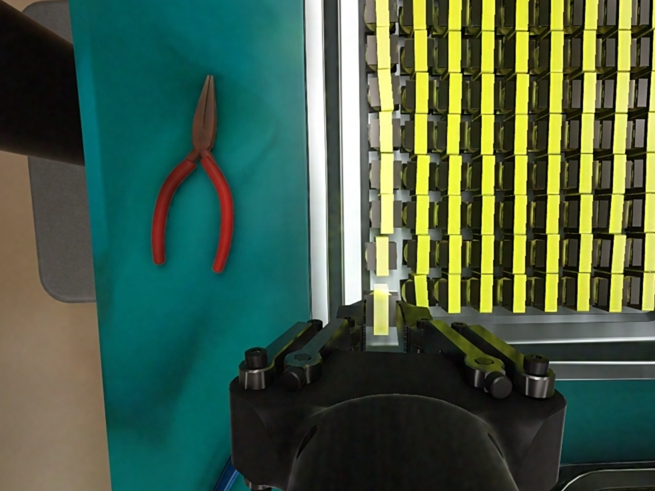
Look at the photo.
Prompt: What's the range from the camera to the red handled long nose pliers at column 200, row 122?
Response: 272 mm.

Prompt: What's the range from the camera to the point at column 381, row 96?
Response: 250 mm.

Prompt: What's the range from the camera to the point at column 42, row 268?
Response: 818 mm.

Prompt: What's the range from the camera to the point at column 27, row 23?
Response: 371 mm.

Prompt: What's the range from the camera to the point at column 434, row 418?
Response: 80 mm.

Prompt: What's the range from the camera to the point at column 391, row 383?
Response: 118 mm.

